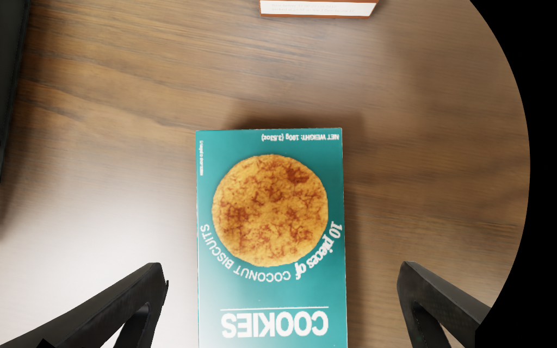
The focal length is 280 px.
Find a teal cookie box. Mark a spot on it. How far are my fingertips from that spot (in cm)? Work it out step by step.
Where the fingertips would meet: pixel (281, 272), depth ≈ 10.5 cm
Teal cookie box: pixel (291, 181), depth ≈ 14.2 cm
Ahead = object depth − fingertip depth = 14.2 − 10.5 = 3.7 cm
Right of the fingertips ≈ 0.5 cm
Down from the fingertips ≈ -3.3 cm
Straight-line distance = √(ahead² + right² + down²) = √(3.7² + 0.5² + (-3.3)²) = 5.0 cm
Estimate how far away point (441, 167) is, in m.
0.187
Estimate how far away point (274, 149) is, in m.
0.143
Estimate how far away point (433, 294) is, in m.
0.080
